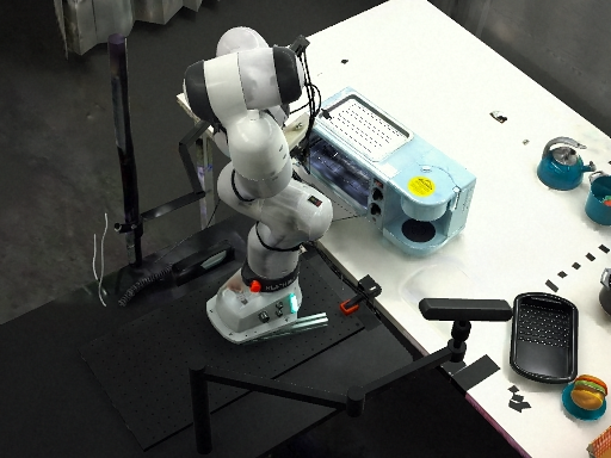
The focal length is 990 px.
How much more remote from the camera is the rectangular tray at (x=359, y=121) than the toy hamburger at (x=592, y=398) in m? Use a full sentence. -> Behind the toy hamburger at (x=592, y=398), at a greater camera distance, sits the rectangular tray at (x=359, y=121), by 0.36 meters.
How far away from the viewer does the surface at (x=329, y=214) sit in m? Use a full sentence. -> The estimated depth of the surface at (x=329, y=214) from the camera is 2.00 meters.
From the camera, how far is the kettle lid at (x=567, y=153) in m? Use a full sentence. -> The scene depth at the kettle lid at (x=567, y=153) is 2.62 meters.
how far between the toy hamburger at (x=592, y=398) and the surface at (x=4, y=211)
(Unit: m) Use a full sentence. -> Measured in 3D, the distance from the toy hamburger at (x=592, y=398) to the surface at (x=4, y=211) is 2.25 meters.
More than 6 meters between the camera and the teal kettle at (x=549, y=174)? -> no
